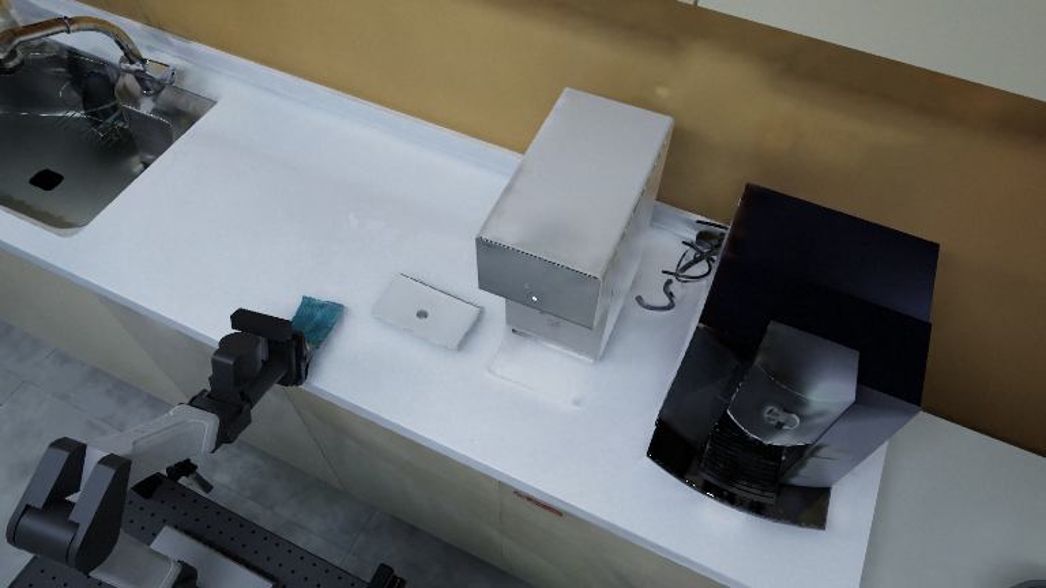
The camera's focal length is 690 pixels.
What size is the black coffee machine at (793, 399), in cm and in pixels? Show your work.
Actual size: about 47.4 cm
Opposite edges: (751, 515), (860, 219)
Size in the image = sqrt((860 - 751)^2 + (515 - 219)^2) = 315 px
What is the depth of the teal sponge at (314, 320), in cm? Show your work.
Actual size: about 7.8 cm
Opposite edges: (295, 311), (332, 329)
Size in the image = sqrt((332 - 295)^2 + (329 - 311)^2) = 41 px
Distance = focal length * actual size / size in the image = 690 * 7.8 / 41 = 131.3 cm
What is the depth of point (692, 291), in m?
1.33
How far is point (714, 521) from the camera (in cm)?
109.1
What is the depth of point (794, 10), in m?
0.67
